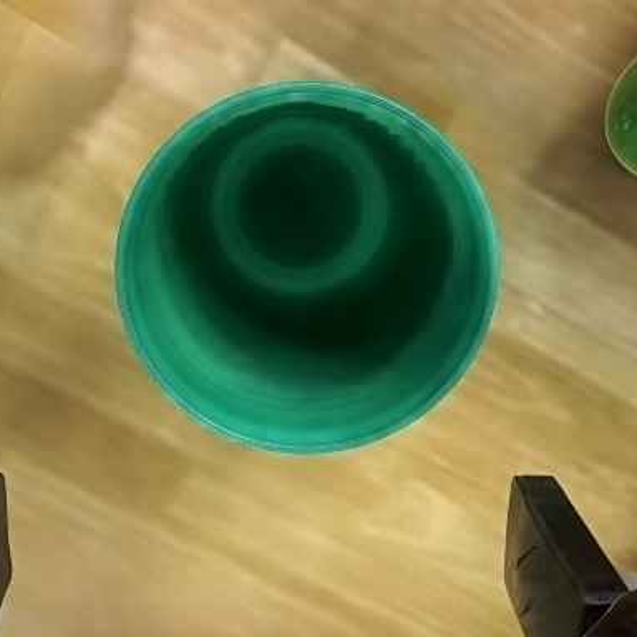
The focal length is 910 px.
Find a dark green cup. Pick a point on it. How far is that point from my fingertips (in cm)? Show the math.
Where the fingertips would meet: pixel (262, 488), depth ≈ 17.0 cm
Dark green cup: pixel (307, 335), depth ≈ 23.8 cm
Ahead = object depth − fingertip depth = 23.8 − 17.0 = 6.8 cm
Right of the fingertips ≈ 1.0 cm
Down from the fingertips ≈ -2.7 cm
Total distance = √(ahead² + right² + down²) = √(6.8² + 1.0² + (-2.7)²) = 7.4 cm
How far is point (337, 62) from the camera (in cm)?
24.6
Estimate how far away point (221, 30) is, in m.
0.244
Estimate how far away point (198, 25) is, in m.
0.243
